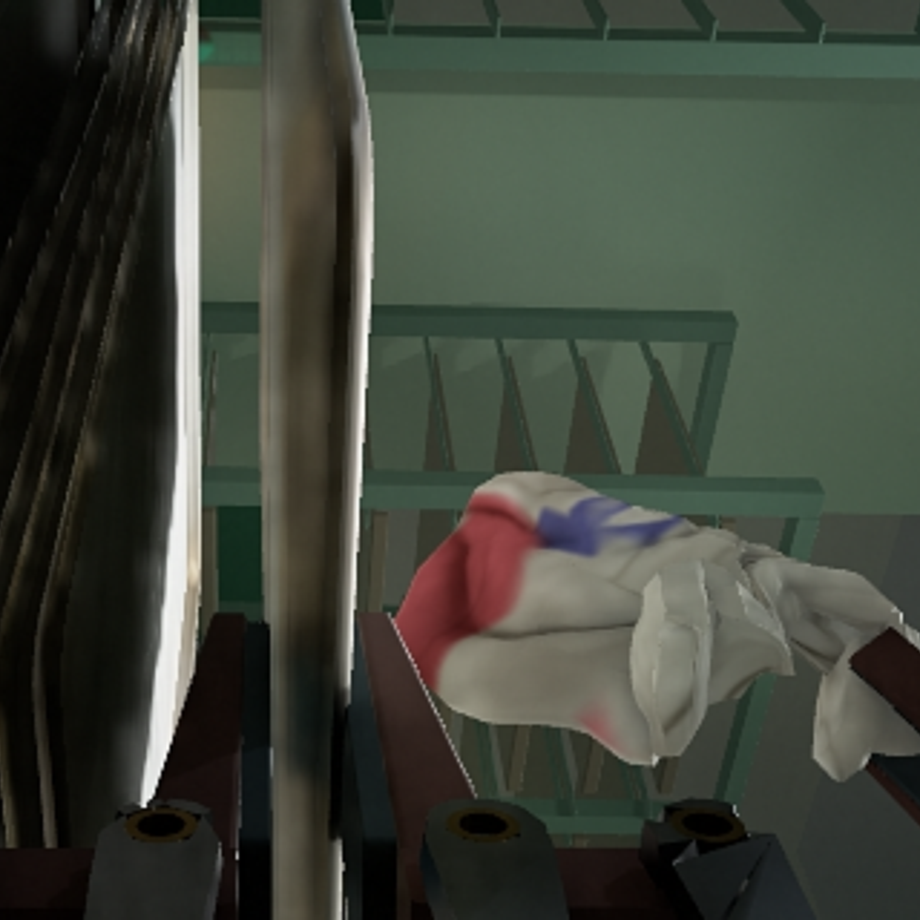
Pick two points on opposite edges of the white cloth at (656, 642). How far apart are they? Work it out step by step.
True span ≈ 17.5 cm
Edges: (422, 566), (911, 725)
Apparent span = √((911 − 422)² + (725 − 566)²) = 514 px
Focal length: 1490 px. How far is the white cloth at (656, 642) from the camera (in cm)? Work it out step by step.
Depth = focal length × true span / apparent span = 1490 × 17.5 / 514 = 50.7 cm
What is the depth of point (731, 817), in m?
0.123
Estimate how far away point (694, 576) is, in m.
0.470
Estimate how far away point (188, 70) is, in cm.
65.1
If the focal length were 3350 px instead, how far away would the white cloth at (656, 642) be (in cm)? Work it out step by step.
Depth = focal length × true span / apparent span = 3350 × 17.5 / 514 = 114.1 cm
